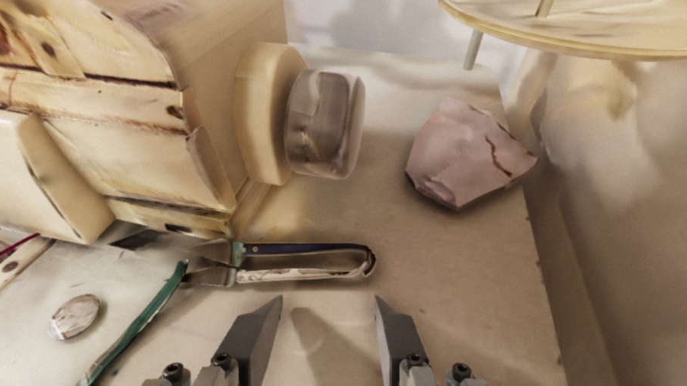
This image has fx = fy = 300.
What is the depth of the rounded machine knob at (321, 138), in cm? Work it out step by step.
Physical size ≈ 6.1 cm
Edge pixels: (316, 176), (331, 70)
Size in the image = √((331 − 316)² + (176 − 70)²) = 107 px
Depth = focal length × physical size ÷ size in the image = 300 × 6.1 ÷ 107 = 17.1 cm
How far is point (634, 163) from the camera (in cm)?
18.5
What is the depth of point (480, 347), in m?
0.15
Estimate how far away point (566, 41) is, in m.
0.09
